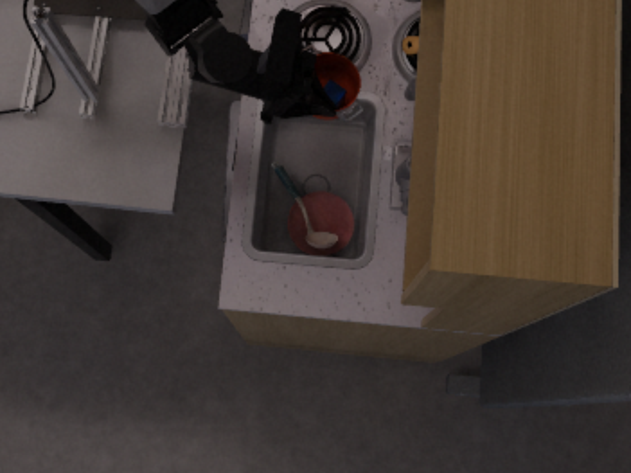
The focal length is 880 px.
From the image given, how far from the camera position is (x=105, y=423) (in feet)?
5.828

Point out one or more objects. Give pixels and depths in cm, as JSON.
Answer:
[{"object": "pink plate", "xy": [331, 218], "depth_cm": 131.4}]

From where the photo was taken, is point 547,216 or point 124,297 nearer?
point 547,216

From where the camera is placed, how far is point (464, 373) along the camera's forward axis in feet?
5.934

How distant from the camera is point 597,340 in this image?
1.076 m

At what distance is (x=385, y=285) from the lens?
123.0cm

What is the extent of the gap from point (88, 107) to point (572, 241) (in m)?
0.704

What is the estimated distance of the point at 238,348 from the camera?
181.1cm

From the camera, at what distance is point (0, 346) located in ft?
5.918

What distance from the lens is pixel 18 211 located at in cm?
186.2

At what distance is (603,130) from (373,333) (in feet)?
2.050

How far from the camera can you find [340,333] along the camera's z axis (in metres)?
1.405

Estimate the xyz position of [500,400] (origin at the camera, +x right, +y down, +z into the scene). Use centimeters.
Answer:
(32.0, 28.4, 157.1)

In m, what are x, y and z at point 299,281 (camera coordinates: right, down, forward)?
(-0.023, 0.062, 1.230)

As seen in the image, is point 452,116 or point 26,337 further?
point 26,337

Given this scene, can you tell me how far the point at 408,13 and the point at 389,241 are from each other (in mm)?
347

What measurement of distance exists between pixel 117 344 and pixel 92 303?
0.337ft
